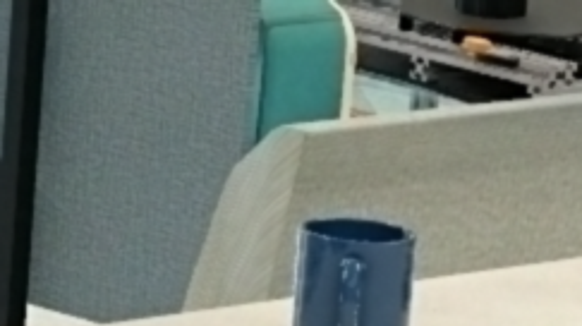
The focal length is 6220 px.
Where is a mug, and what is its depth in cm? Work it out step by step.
Position in the image: (353, 281)
Endpoints: (294, 293), (411, 303)
Size in pixels = sqrt((411 - 294)**2 + (303 - 293)**2) = 117 px
Actual size ~ 7.9 cm
Depth = focal length * actual size / size in pixels = 6220 * 7.9 / 117 = 420.0 cm
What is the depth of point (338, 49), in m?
4.939
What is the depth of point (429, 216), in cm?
482.0
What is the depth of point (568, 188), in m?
4.944
